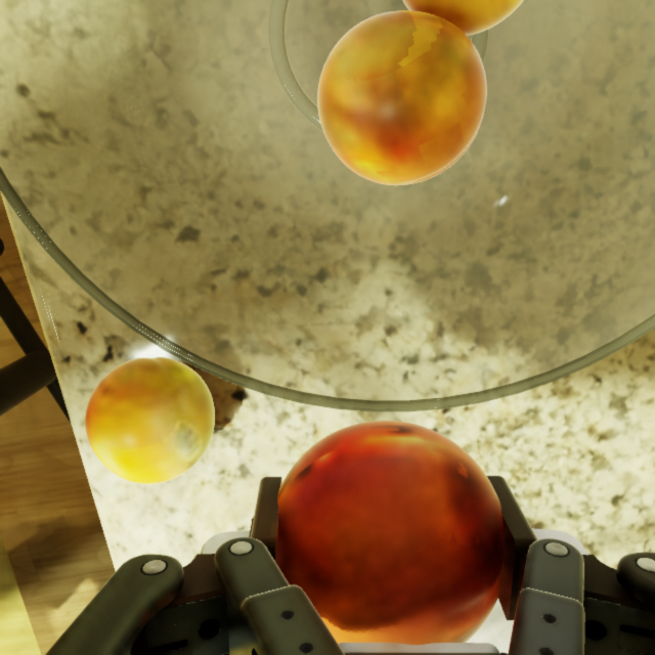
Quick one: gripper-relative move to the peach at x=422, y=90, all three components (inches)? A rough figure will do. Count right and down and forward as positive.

[1, -5, 2]

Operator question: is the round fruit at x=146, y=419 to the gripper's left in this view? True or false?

True

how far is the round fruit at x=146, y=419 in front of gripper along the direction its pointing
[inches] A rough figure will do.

3

